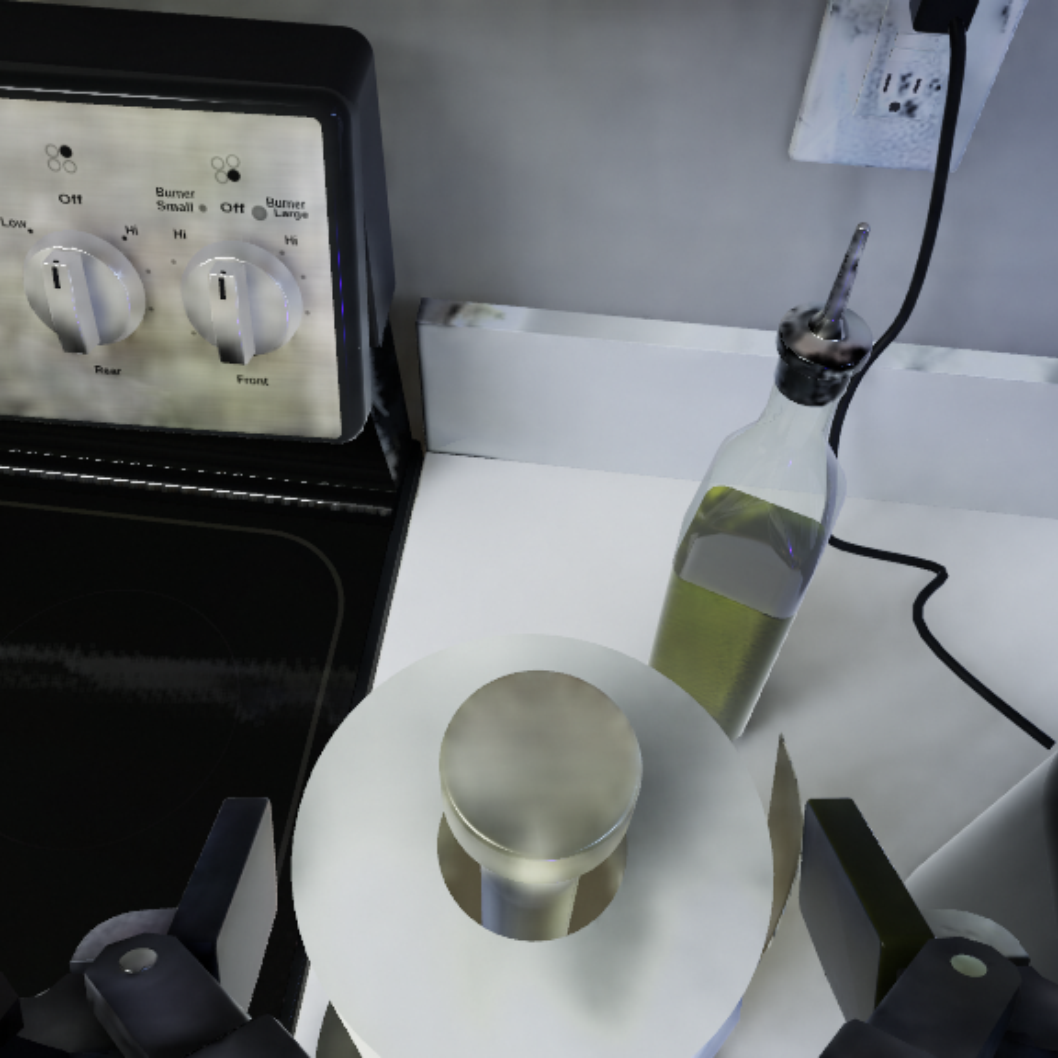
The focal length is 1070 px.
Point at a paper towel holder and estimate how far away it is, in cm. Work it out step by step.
Pixel: (524, 820)
Opposite edges: (454, 833), (642, 770)
Size in pixels = sqrt((642 - 454)^2 + (833 - 770)^2) = 198 px
Physical size ≈ 3.5 cm
Distance = focal length * physical size / size in pixels = 1070 * 3.5 / 198 = 18.9 cm
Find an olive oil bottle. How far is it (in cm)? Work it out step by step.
Pixel: (748, 572)
Opposite edges: (681, 523), (810, 582)
Size in pixels = sqrt((810 - 681)^2 + (582 - 523)^2) = 142 px
Physical size ≈ 5.6 cm
Distance = focal length * physical size / size in pixels = 1070 * 5.6 / 142 = 42.2 cm
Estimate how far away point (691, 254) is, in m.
0.561
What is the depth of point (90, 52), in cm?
43.2
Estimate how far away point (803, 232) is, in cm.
54.0
